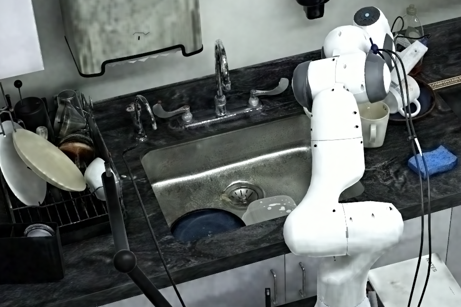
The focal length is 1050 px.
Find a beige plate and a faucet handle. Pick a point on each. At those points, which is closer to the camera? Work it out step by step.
Beige plate: pixel (57, 167), depth ≈ 261.7 cm
Faucet handle: pixel (279, 88), depth ≈ 300.1 cm
Comparison: 261.7 < 300.1
Closer: beige plate
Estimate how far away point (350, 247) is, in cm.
221.1
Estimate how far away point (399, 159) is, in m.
2.854
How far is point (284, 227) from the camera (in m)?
2.237
